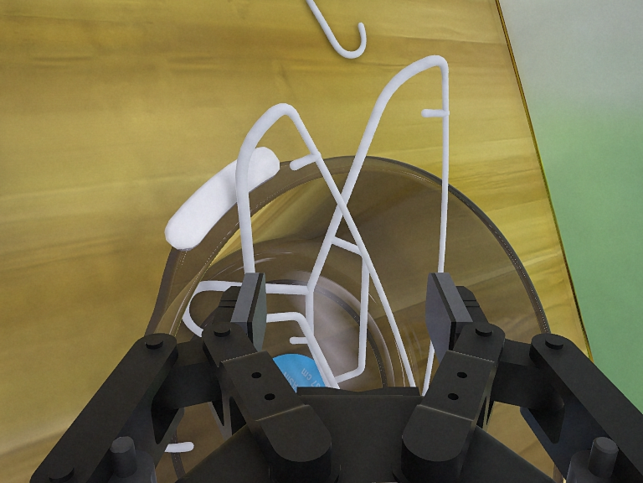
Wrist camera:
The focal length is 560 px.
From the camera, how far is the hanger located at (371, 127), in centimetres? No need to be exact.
37 centimetres
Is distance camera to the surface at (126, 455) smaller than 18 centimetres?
yes
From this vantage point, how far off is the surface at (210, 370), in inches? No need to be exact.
6 inches
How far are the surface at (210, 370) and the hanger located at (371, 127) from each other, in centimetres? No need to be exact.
25 centimetres
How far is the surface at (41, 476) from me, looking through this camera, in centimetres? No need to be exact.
11 centimetres
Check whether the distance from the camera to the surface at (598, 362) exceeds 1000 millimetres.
no
